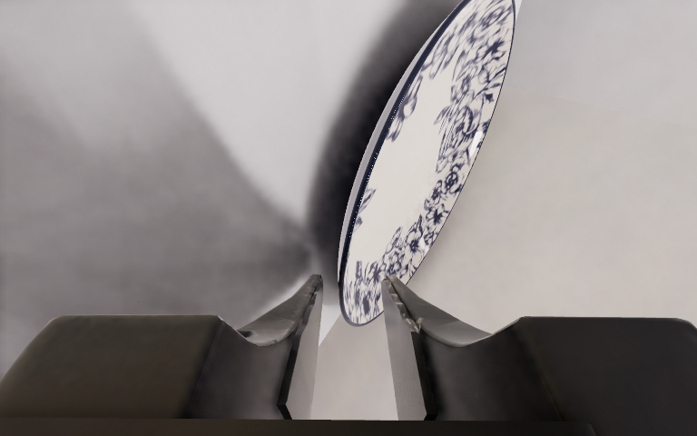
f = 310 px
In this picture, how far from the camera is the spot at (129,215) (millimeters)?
approximately 72 mm
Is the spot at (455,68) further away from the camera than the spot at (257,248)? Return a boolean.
true
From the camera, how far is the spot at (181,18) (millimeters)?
approximately 63 mm
